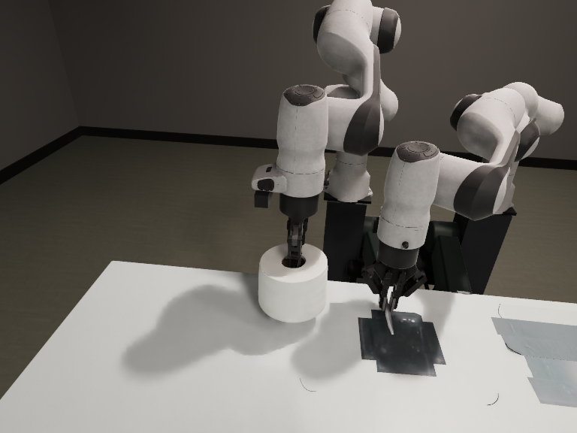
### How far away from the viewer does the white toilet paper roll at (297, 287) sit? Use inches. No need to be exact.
28

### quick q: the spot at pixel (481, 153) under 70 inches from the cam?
Yes.

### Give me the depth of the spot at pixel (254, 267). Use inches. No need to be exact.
84

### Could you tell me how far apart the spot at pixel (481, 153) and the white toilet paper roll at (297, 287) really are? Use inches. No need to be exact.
19

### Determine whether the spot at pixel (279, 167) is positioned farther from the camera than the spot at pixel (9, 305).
No.

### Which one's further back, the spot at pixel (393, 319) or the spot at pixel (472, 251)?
spot at pixel (472, 251)

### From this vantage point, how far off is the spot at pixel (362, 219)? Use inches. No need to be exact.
57

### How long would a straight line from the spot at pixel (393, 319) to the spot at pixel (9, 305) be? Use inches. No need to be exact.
73

